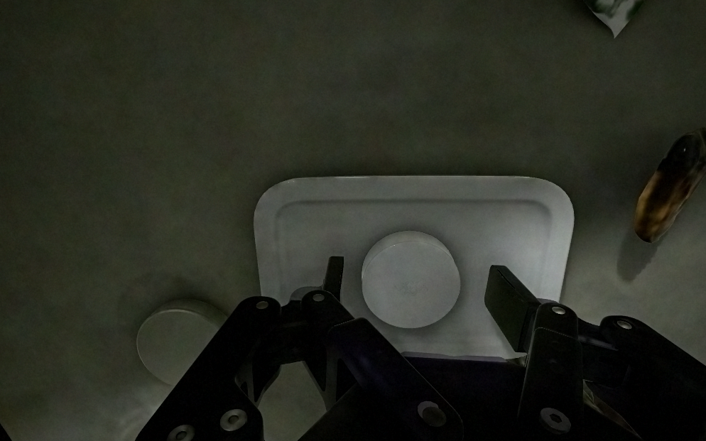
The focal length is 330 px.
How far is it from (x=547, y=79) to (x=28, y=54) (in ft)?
0.911

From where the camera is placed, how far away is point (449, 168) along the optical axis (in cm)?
19.1

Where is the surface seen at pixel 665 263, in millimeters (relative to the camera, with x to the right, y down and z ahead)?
(192, 26, 204)

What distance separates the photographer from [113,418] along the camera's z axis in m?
0.260

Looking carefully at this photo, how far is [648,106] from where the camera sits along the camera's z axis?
6.97 inches

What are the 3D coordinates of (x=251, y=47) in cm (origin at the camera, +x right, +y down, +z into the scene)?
(-5.3, -9.1, 17.6)

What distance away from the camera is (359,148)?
190 millimetres

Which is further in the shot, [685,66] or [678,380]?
[685,66]

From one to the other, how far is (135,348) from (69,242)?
0.085 metres

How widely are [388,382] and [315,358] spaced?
49mm

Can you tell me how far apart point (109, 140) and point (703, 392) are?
26.9 cm

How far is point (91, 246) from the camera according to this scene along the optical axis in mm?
215

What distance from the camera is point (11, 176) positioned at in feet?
0.667

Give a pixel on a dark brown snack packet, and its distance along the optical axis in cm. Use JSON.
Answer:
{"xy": [680, 186], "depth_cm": 14.8}

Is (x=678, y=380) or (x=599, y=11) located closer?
(x=678, y=380)

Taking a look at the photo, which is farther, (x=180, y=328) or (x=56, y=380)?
(x=56, y=380)

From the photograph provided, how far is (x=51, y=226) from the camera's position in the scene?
212 mm

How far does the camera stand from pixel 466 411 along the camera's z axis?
76 millimetres
